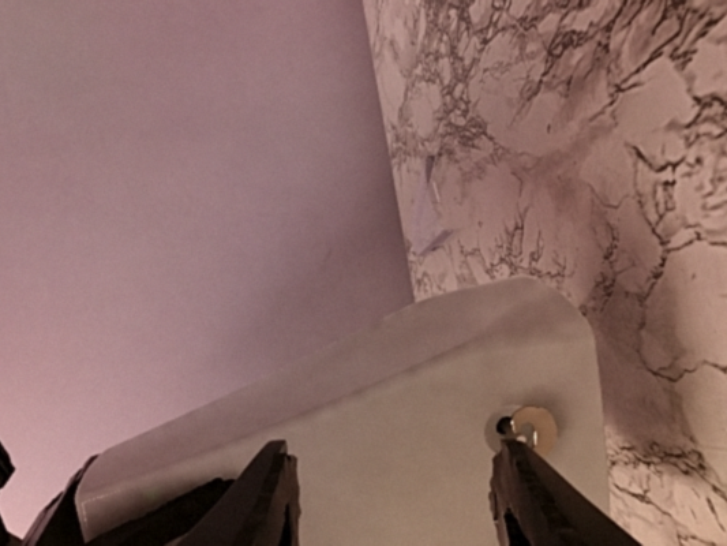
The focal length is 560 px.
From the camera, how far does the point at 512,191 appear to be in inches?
14.41

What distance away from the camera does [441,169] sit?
20.44 inches

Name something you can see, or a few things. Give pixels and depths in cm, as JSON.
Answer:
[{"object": "clear metronome cover", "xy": [423, 227], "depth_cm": 55.1}]

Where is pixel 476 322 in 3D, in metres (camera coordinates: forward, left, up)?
(0.221, -0.045, -0.020)

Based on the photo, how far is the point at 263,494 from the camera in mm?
83

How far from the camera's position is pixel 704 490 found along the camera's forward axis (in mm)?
226

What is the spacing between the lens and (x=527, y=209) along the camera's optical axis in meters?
0.348

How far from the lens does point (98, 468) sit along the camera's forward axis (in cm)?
22.1

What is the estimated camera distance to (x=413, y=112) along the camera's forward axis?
580 millimetres

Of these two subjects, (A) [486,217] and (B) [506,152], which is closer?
(B) [506,152]

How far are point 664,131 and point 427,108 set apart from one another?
1.103 feet

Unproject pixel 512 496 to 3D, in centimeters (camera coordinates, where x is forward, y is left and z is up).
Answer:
(9.1, -2.4, -3.6)

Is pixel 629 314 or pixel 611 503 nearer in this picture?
pixel 629 314

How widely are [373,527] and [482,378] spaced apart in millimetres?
69

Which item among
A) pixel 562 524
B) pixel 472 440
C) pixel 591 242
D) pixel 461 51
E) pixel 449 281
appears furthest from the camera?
pixel 449 281

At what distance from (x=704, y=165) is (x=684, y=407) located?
10.1cm

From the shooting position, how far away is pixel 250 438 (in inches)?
7.97

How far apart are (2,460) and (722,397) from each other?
0.280 m
